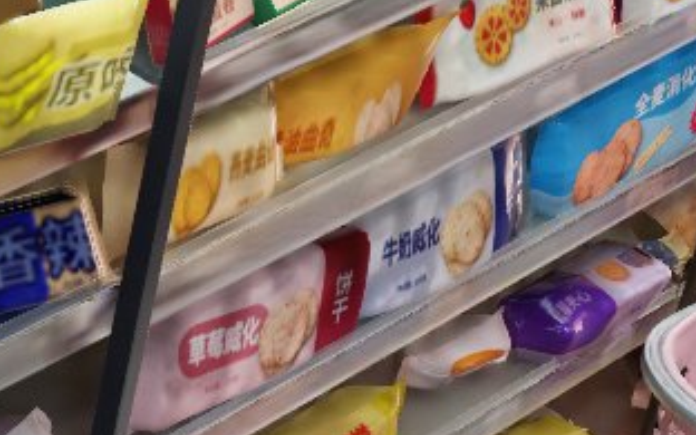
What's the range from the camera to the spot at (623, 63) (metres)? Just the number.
3.17
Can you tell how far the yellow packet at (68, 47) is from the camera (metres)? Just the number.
2.45
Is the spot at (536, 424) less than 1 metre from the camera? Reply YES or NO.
NO
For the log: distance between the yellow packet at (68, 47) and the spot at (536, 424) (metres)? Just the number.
1.23
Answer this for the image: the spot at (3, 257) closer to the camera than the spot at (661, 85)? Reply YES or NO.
YES
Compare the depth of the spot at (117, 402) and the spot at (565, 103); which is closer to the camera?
spot at (117, 402)
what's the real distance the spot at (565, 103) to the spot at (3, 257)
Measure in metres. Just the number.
0.67
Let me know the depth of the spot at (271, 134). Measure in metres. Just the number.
2.80
